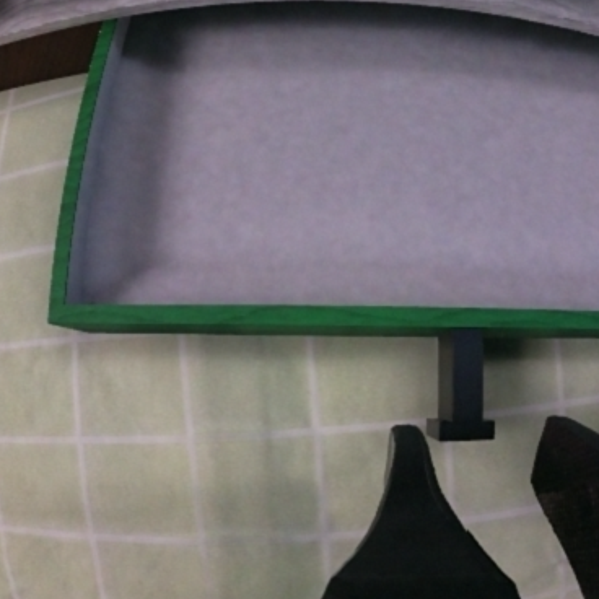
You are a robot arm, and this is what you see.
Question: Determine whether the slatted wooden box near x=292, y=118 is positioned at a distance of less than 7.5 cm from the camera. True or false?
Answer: false

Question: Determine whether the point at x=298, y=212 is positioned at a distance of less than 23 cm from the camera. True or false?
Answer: true

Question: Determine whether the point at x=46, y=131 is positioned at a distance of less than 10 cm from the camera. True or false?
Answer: false

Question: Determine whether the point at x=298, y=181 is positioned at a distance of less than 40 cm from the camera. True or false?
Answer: true

